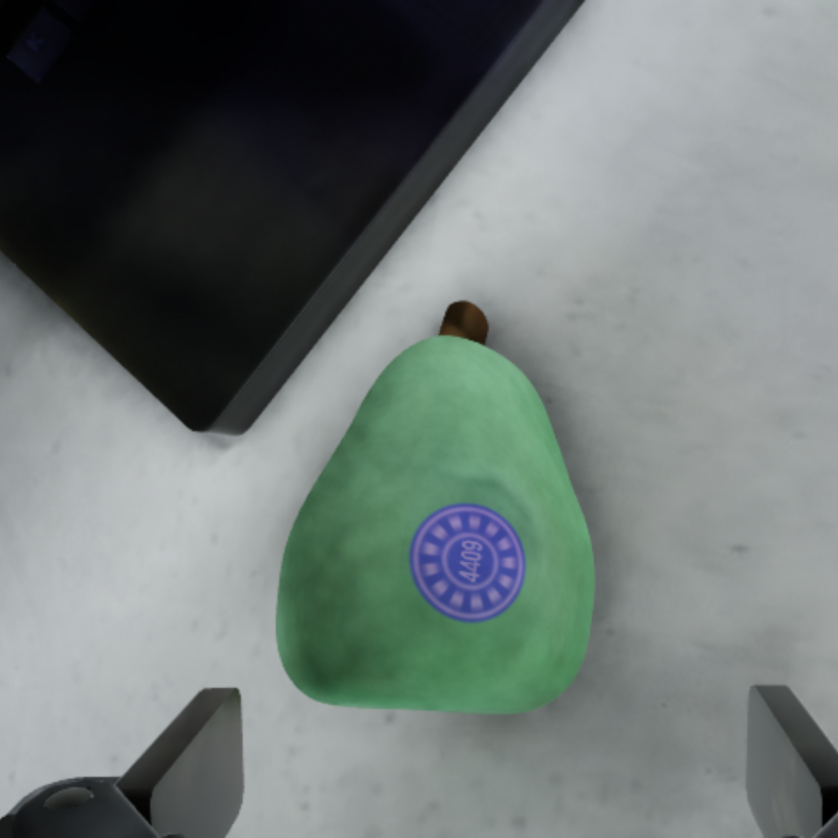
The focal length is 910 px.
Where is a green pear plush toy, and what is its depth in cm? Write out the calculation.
Position in the image: (440, 442)
Opposite edges: (305, 499), (581, 512)
Size in pixels = sqrt((581 - 305)**2 + (512 - 499)**2) = 276 px
Actual size ~ 5.5 cm
Depth = focal length * actual size / size in pixels = 910 * 5.5 / 276 = 18.1 cm
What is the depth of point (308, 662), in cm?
16.5
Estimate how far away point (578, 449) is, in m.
0.213
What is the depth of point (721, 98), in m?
0.212
